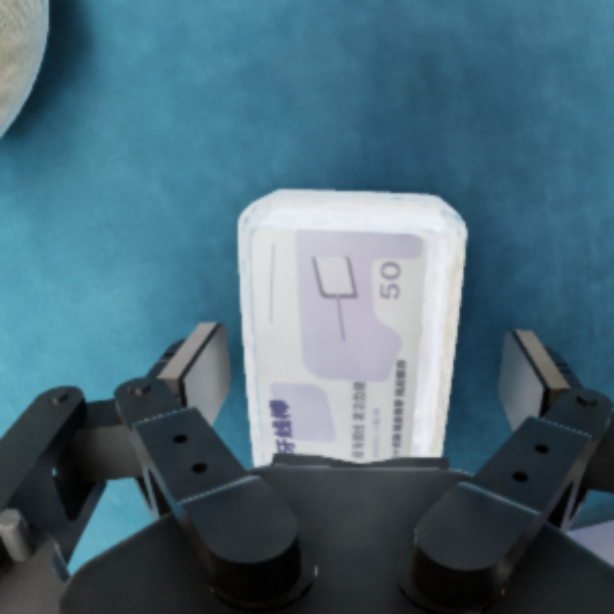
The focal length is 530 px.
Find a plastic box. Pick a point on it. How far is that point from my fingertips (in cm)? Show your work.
Where the fingertips would meet: at (365, 351), depth: about 15.5 cm
Plastic box: at (358, 261), depth: about 13.3 cm
Ahead = object depth - fingertip depth = 13.3 - 15.5 = -2.2 cm
Right of the fingertips: about -0.1 cm
Down from the fingertips: about -2.4 cm
Total distance = sqrt(ahead^2 + right^2 + down^2) = sqrt((-2.2)^2 + (-0.1)^2 + (-2.4)^2) = 3.3 cm
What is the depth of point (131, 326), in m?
0.175
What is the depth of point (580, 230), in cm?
16.0
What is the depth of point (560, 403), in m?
0.105
